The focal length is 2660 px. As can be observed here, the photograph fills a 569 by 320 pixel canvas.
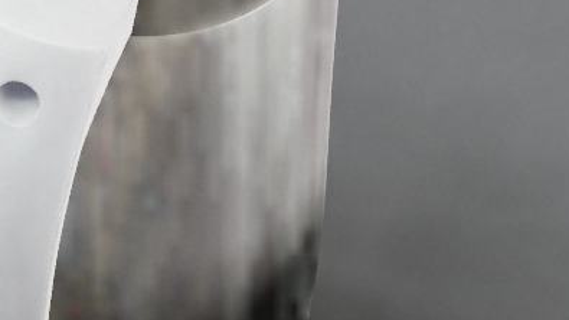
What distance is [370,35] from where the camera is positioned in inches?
28.98

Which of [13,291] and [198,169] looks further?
[198,169]

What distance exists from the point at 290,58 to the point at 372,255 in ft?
0.610

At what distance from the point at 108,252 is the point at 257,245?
0.113ft

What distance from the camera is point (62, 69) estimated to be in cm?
46.3

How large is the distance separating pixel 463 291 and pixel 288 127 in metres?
0.168

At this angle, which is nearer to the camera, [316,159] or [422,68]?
[316,159]

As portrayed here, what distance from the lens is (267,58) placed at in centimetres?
50.9

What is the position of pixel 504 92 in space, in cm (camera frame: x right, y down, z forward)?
(6.0, -1.8, 72.9)

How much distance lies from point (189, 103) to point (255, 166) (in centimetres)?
3.3

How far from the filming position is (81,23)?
0.465 m

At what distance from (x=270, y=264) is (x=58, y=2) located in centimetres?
12.1

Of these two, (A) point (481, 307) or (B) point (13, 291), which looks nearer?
(B) point (13, 291)

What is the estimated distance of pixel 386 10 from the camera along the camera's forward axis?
0.741 m

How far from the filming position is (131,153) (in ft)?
1.691

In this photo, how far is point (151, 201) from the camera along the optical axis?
1.734ft

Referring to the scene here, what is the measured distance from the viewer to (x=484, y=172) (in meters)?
0.714

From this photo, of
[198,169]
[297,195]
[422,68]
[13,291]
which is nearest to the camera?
[13,291]

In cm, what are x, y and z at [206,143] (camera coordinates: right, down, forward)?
(-1.5, -0.3, 51.8)

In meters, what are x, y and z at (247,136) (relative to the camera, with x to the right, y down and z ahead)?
(-0.007, -0.005, 0.524)

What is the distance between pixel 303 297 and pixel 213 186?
0.267ft

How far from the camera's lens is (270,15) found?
500 mm

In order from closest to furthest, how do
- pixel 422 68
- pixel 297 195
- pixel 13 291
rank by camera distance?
pixel 13 291 → pixel 297 195 → pixel 422 68
